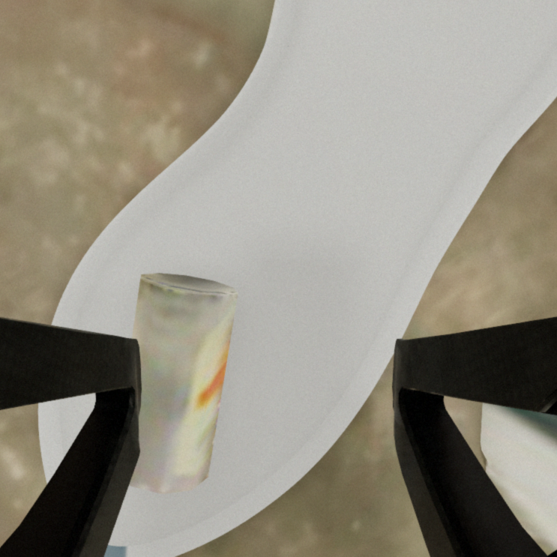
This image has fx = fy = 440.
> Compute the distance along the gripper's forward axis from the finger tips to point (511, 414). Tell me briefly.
Something like 75 mm.
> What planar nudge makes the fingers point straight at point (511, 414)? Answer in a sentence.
Move the gripper 97 mm right and 48 mm down.
